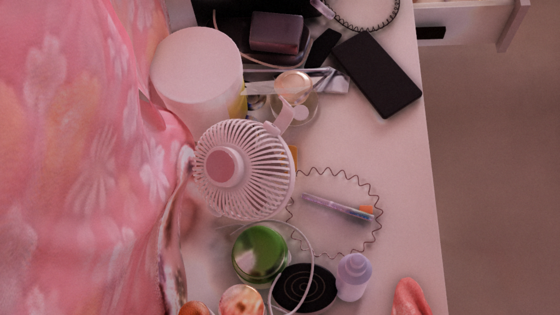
Input: Find the depth of the green jar near (252, 249). Roughly is fine.
Output: Estimated at 29 inches.
Input: Roughly how far is the pale lavender bottle near (352, 275) from the clip fan near (241, 170) in the actual scene? Roughly is fine.
Output: Just about 7 inches.
Input: I want the one farther from the camera, the black phone near (393, 93) or the pale lavender bottle near (352, 275).
Output: The black phone lies farther out.
Input: Report the depth value at the clip fan near (241, 170). Roughly is fine.
Output: About 27 inches from the camera.
Input: For this image, is point (169, 103) less than 10 inches away from the camera?
Output: no
Input: what is the distance from camera to point (261, 8) minus the distance to point (210, 154)
Roughly is fine.
Output: Roughly 8 inches.
Input: At what distance from the camera does point (271, 52) appear? Roughly is fine.
Output: Estimated at 35 inches.
Input: How much is the distance from the green jar near (252, 249) to point (261, 8)? Roughly is fine.
Output: I get 15 inches.
